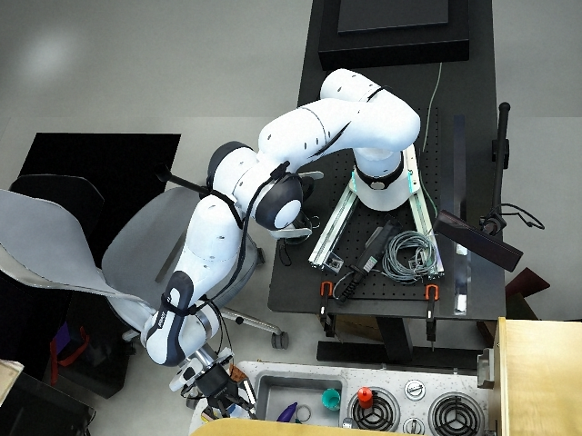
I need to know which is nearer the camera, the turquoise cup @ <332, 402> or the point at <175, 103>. The closer one is the turquoise cup @ <332, 402>.
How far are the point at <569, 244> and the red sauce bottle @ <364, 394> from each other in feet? Roughly 3.8 feet in a straight line.
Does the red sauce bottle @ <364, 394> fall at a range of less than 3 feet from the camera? No.
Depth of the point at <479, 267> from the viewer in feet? I'd estimate 5.1 feet.
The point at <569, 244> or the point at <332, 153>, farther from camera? The point at <569, 244>, it's more distant.
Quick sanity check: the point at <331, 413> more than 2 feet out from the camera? Yes.
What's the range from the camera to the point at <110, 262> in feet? The camera is 7.0 feet from the point at <110, 262>.
